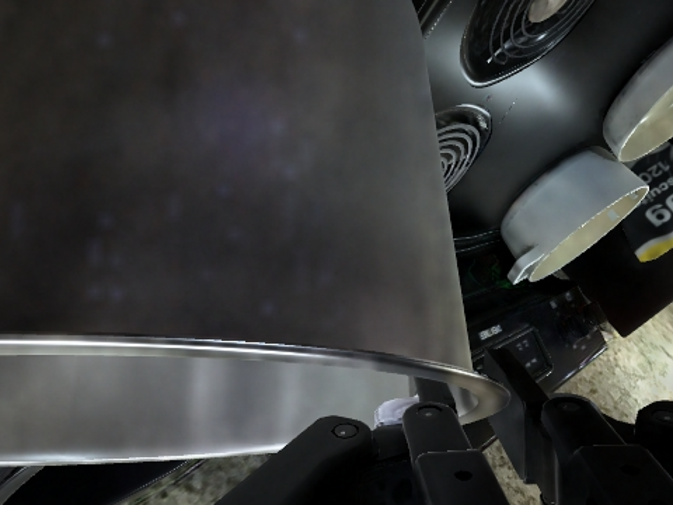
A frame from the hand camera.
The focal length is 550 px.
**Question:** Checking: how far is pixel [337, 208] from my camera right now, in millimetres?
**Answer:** 92 mm

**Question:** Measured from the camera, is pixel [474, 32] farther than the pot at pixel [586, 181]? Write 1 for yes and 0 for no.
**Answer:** 0

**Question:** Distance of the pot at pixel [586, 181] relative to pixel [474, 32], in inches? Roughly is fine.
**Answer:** 16 in

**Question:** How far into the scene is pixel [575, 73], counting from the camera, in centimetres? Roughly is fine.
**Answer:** 65 cm

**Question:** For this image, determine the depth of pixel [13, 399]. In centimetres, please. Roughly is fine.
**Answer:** 21 cm

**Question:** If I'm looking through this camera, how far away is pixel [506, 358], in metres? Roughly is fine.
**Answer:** 0.15 m

